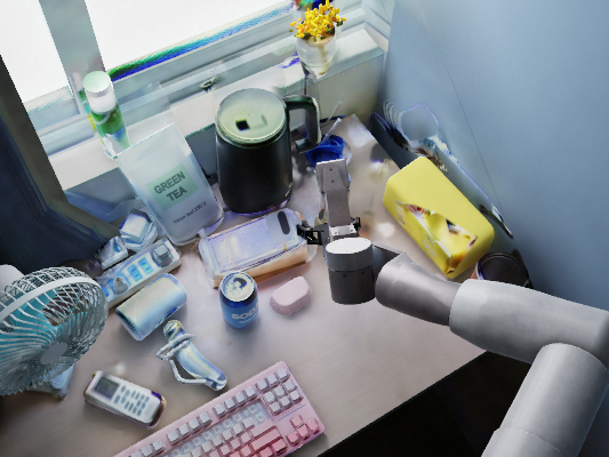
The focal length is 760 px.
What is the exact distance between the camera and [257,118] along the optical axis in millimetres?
1297

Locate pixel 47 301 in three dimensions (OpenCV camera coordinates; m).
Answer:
(-0.370, 0.105, 1.085)

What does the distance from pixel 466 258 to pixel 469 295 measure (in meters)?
0.40

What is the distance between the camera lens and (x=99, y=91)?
119.0 cm

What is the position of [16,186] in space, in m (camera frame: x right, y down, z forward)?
(-0.448, -0.065, 1.172)

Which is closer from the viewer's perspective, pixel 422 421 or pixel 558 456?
pixel 558 456

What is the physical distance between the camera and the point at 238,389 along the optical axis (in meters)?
1.27

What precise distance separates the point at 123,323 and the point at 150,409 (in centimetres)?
15.7

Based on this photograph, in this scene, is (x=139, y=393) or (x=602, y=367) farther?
(x=139, y=393)

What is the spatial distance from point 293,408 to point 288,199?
0.42m

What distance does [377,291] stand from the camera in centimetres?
103.2

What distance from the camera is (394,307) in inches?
40.44

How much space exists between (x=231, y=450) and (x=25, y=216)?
20.34 inches

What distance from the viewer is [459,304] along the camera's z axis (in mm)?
958

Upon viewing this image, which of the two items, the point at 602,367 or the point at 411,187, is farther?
the point at 411,187

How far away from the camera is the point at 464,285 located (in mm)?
976

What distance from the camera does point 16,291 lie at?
1.08 meters
